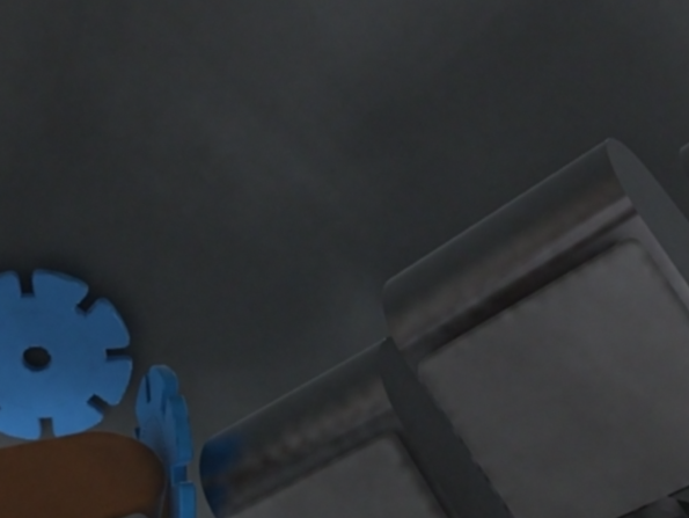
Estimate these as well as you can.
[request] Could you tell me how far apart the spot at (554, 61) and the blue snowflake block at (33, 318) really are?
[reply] 9.3 centimeters
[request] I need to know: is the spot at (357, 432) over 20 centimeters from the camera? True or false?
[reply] false
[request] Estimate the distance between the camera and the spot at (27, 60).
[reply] 16.7 centimeters
